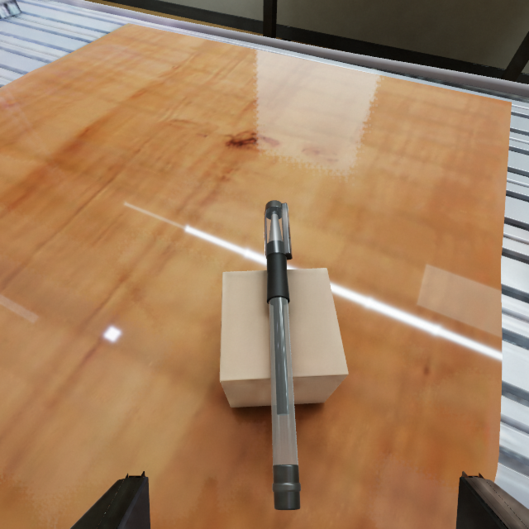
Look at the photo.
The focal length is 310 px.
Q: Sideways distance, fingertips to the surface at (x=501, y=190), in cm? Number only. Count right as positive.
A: +22
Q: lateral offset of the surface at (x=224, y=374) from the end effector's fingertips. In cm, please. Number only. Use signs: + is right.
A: -3
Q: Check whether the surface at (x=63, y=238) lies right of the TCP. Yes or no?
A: no
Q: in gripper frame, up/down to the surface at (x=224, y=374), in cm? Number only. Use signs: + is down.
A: -2
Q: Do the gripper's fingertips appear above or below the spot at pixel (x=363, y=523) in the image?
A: above
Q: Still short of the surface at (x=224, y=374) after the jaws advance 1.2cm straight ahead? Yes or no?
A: yes
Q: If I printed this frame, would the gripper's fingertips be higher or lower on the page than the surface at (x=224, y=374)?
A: lower
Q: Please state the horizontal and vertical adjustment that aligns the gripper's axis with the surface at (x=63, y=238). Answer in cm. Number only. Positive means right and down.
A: [-18, -8]
